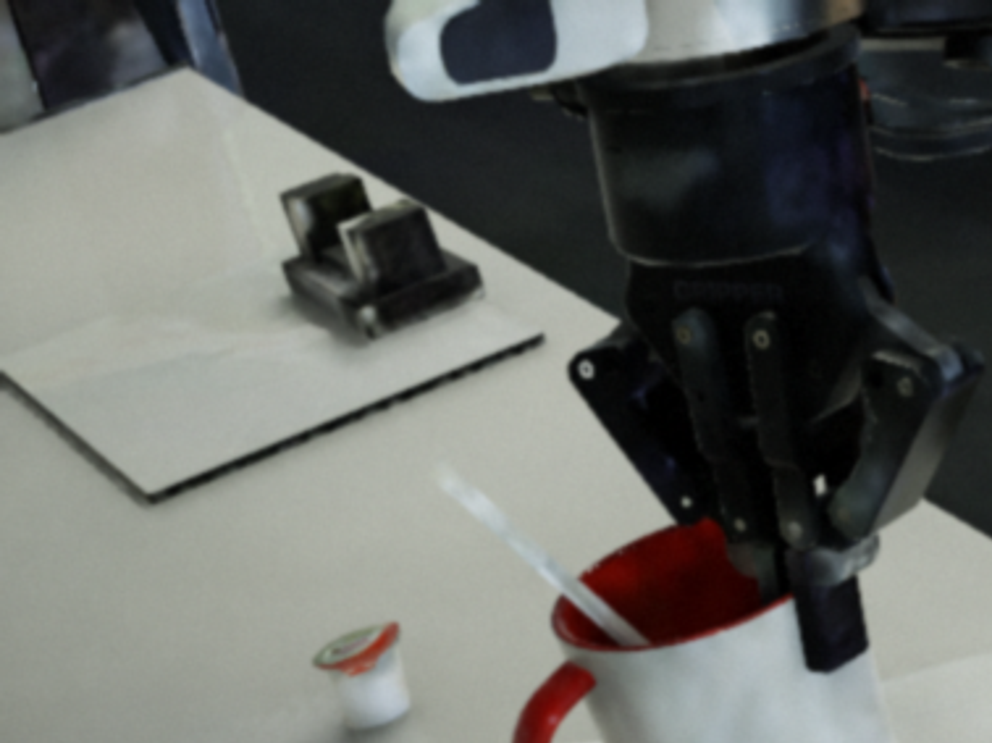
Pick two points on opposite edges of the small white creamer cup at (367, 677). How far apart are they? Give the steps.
Real size ≈ 2.7 cm
Edge pixels: (331, 687), (402, 669)
Apparent size = √((402 − 331)² + (687 − 669)²) = 73 px
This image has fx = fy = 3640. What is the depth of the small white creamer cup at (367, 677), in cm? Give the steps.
Distance = focal length × real size / apparent size = 3640 × 2.7 / 73 = 134.6 cm
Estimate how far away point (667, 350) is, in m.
1.015
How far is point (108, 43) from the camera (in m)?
2.403
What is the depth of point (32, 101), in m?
2.394
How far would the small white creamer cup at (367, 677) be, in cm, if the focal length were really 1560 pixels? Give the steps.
Distance = focal length × real size / apparent size = 1560 × 2.7 / 73 = 57.7 cm
